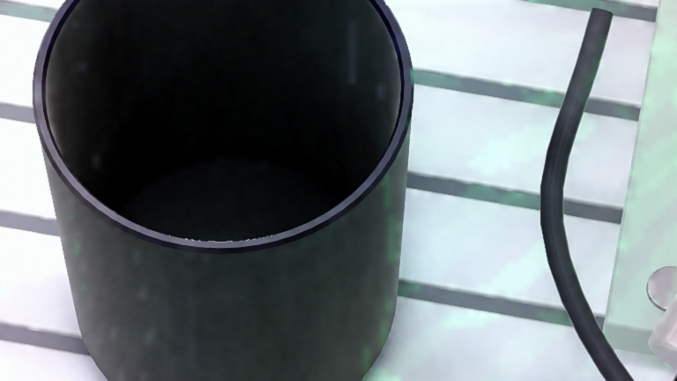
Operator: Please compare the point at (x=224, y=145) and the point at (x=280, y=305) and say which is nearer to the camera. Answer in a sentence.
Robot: Between the point at (x=224, y=145) and the point at (x=280, y=305), the one more in the foreground is the point at (x=280, y=305).
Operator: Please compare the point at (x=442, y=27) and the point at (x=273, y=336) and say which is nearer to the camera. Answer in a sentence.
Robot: Between the point at (x=442, y=27) and the point at (x=273, y=336), the one more in the foreground is the point at (x=273, y=336).
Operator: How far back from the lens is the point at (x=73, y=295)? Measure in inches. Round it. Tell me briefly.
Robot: The point at (x=73, y=295) is at a depth of 25 inches.
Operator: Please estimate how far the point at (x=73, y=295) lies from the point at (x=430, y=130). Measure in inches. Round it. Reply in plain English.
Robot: Straight-line distance, the point at (x=73, y=295) to the point at (x=430, y=130): 4 inches.
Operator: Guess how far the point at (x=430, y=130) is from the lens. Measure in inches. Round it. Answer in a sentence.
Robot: Along the camera's viewing axis, the point at (x=430, y=130) is 27 inches out.
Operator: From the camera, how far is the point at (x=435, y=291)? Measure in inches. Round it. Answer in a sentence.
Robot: From where the picture was taken, the point at (x=435, y=291) is about 26 inches away.
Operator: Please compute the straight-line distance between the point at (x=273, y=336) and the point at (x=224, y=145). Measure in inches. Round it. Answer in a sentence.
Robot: Taking depth into account, the point at (x=273, y=336) and the point at (x=224, y=145) are 4 inches apart.
